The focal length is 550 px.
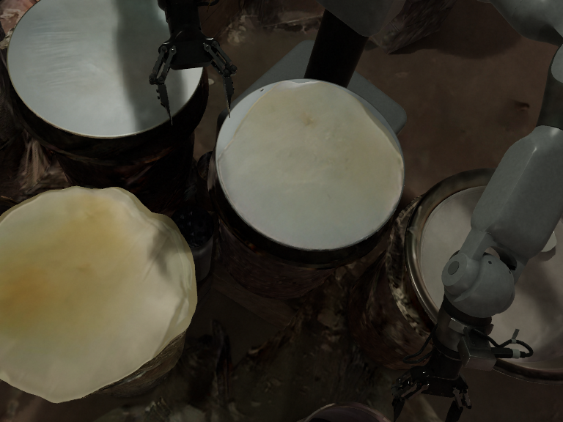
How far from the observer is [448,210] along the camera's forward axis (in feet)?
4.430

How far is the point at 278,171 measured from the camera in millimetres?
1119

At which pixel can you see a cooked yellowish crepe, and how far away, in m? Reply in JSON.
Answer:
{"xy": [299, 174], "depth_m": 1.123}

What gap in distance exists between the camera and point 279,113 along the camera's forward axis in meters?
1.172

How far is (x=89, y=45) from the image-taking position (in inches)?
45.74

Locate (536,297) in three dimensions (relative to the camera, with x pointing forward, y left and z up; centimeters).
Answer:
(128.6, -59.6, -20.3)

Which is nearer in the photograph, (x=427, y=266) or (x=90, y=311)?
(x=90, y=311)

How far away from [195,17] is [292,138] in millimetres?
385

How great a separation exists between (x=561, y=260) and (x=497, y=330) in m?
0.261

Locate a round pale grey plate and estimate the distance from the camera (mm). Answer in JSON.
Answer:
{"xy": [223, 138], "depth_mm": 1133}

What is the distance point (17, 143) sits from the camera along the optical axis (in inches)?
63.60

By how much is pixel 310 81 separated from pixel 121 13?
43.9 centimetres

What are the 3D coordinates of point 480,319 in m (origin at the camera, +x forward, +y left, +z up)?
(0.821, -0.296, -0.162)

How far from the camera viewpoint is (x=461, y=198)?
4.480 feet

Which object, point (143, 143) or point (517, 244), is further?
point (143, 143)

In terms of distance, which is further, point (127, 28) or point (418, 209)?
point (418, 209)

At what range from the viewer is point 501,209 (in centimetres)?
77.2

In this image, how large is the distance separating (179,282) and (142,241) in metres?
0.107

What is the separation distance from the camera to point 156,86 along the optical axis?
1.149 meters
